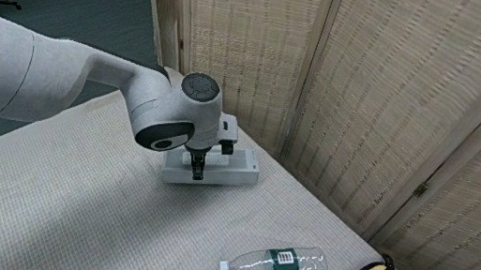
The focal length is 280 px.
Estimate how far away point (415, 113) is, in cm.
65.0
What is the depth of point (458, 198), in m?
0.647
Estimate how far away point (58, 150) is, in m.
0.856
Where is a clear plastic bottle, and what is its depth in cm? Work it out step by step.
Position in the image: (270, 263)
Opposite edges: (227, 269), (327, 262)
Apparent size = sqrt((327 - 227)**2 + (269 - 262)**2) = 100 px
Physical size ~ 21.0 cm
Depth = focal length * physical size / apparent size = 280 * 21.0 / 100 = 58.8 cm
